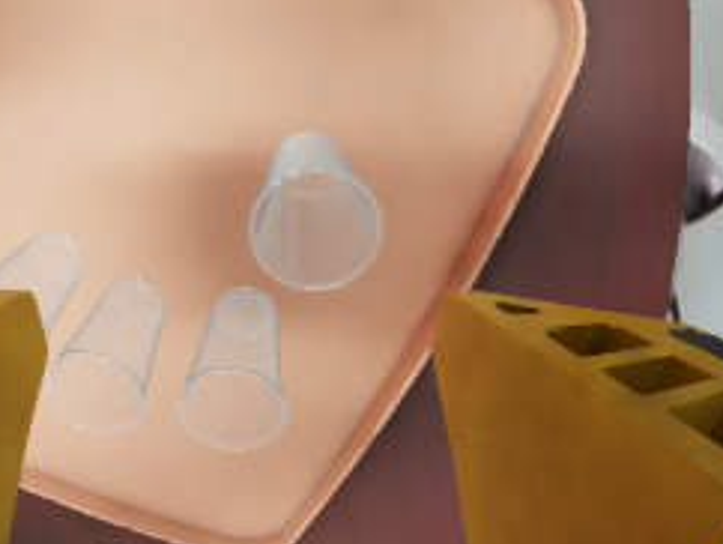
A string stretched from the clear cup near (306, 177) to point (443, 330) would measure ten centimetres.
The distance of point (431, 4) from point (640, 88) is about nine centimetres.
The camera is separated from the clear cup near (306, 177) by eighteen centimetres.
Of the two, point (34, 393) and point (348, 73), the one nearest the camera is point (34, 393).
